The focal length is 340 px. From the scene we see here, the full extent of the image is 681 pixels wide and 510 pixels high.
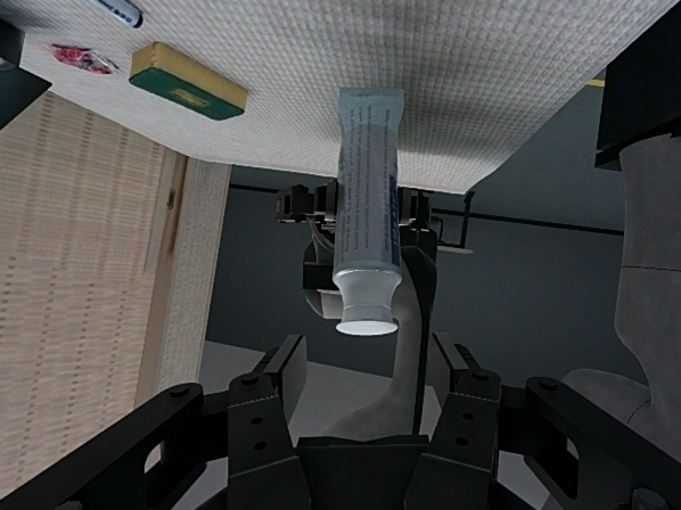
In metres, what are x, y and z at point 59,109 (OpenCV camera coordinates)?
(-0.568, -0.302, 0.753)

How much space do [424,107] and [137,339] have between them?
894mm

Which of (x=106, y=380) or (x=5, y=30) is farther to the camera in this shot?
(x=106, y=380)

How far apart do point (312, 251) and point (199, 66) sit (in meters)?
0.237

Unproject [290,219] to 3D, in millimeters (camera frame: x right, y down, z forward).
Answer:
(-32, -26, 239)

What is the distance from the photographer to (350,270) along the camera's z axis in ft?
0.545

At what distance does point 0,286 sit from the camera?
0.738 metres

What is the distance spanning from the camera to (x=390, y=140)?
0.208 m

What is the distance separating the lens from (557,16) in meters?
0.199

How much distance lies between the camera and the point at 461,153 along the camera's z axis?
19.37 inches

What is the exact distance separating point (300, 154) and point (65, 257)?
21.91 inches

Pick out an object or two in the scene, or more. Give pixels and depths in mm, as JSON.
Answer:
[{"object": "toothpaste tube", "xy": [372, 264], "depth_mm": 163}, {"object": "small red candy packet", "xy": [91, 64], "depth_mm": 406}]

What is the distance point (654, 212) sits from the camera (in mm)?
320

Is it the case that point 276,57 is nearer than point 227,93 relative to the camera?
Yes

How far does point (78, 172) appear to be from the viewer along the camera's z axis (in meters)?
0.788

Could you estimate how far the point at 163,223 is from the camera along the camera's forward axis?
91.7cm

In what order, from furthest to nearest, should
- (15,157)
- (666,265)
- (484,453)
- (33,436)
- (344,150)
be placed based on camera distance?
(33,436), (15,157), (666,265), (344,150), (484,453)

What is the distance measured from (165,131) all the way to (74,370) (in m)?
0.578
